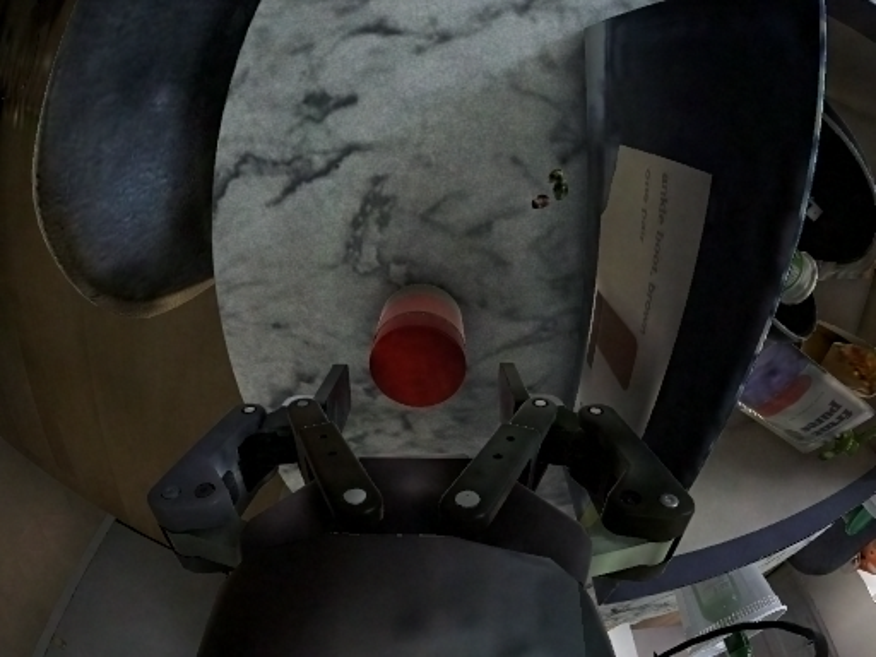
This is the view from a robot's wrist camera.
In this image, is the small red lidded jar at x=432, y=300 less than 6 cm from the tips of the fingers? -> yep
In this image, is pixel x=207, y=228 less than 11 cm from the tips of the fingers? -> nope
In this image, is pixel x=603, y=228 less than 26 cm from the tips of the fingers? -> yep
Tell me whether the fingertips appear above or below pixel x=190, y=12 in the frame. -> below
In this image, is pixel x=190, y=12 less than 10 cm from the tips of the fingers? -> nope
